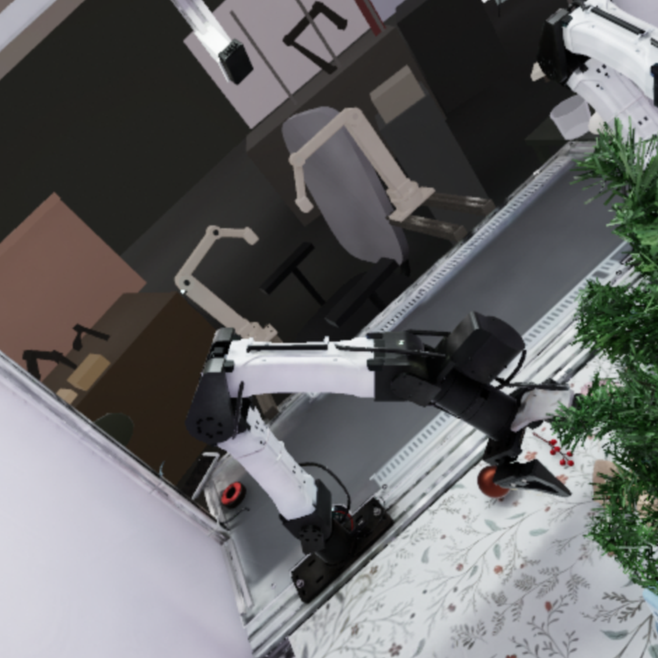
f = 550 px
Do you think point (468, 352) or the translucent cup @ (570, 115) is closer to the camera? Point (468, 352)
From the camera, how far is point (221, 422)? 68.7 centimeters
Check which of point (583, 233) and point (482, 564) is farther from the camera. Point (583, 233)
